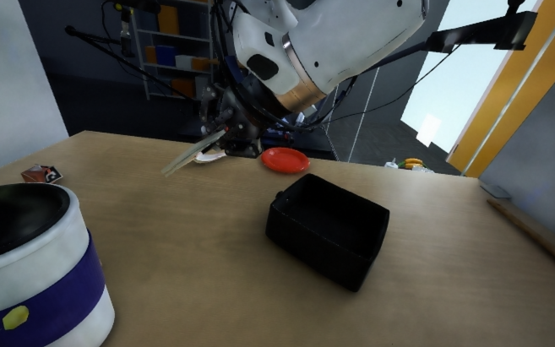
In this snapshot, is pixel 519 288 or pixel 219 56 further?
pixel 519 288

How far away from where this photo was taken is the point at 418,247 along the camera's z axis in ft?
1.25

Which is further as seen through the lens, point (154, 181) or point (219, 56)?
point (154, 181)

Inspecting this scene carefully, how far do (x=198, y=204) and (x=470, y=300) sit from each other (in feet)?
1.52

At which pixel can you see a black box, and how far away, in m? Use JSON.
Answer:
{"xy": [345, 224], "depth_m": 0.410}

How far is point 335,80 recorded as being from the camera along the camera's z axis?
242 millimetres

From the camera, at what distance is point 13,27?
0.48 m

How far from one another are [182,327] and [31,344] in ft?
0.39

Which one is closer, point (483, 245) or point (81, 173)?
point (483, 245)

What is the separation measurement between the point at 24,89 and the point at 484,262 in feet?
3.38

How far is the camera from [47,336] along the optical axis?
0.18m

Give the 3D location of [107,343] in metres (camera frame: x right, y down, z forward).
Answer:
(-0.171, 0.172, 0.233)

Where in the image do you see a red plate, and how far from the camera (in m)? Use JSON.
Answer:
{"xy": [299, 163], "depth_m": 0.594}

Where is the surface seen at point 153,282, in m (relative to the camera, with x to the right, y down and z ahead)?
(-0.157, 0.138, 0.289)

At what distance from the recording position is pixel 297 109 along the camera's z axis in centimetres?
27.1

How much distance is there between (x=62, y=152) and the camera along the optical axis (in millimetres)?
517

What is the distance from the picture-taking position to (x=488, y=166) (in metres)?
0.62

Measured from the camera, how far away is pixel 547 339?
27.1 cm

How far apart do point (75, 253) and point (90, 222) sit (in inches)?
9.18
